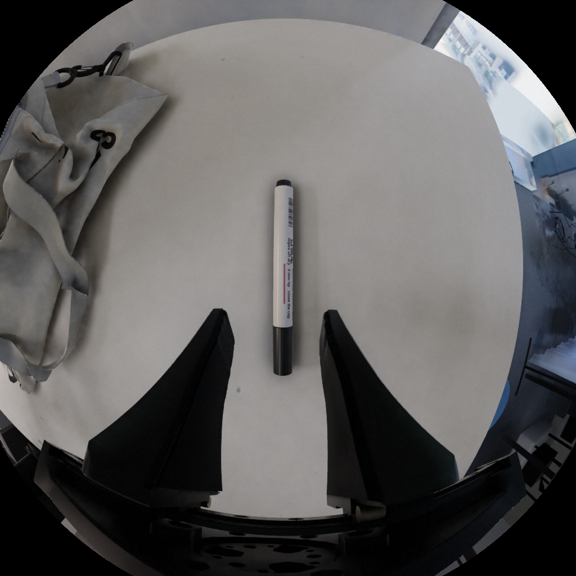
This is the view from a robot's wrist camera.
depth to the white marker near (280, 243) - 14.6 cm.
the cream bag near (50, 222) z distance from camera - 10.9 cm.
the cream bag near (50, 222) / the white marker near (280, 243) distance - 20.4 cm.
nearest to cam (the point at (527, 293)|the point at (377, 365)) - The point at (377, 365).
